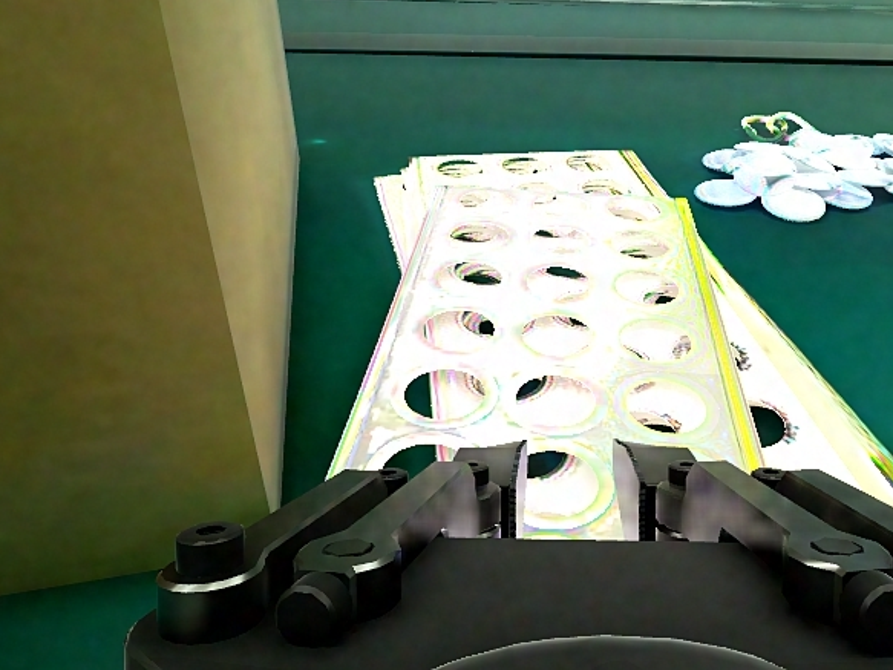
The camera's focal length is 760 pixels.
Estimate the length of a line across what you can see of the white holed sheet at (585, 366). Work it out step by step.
True size ≈ 12.1 cm
Opposite edges: (373, 355), (739, 375)
Size in the image = √((739 − 373)² + (375 − 355)²) = 367 px
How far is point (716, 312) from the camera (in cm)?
28.4
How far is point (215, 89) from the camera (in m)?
0.173
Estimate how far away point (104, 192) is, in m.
0.140
